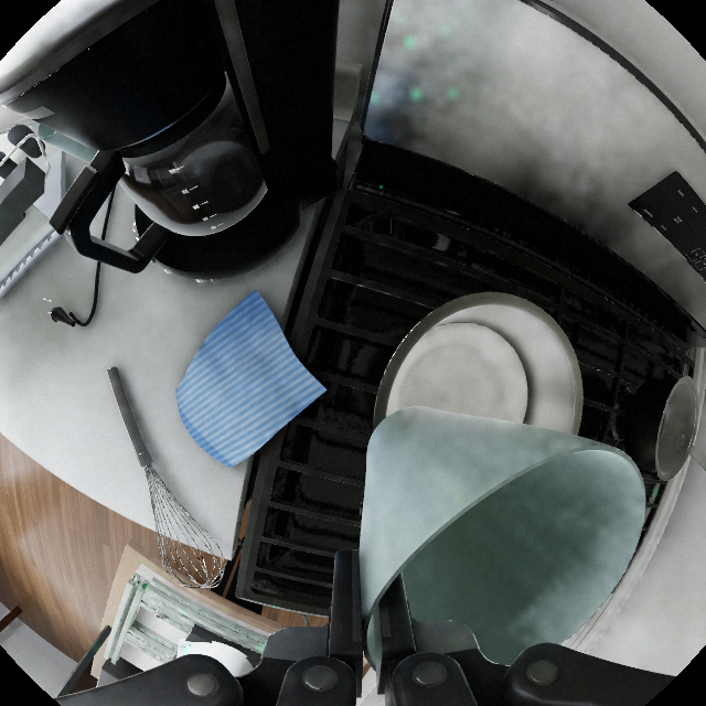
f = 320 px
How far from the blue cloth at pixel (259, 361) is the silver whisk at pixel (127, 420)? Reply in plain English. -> roughly 18.8 centimeters
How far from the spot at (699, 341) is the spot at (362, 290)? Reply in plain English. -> roughly 67.2 centimeters
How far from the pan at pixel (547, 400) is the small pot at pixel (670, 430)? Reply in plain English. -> roughly 36.4 centimeters
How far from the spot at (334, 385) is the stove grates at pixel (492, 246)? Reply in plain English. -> roughly 24.8 centimeters
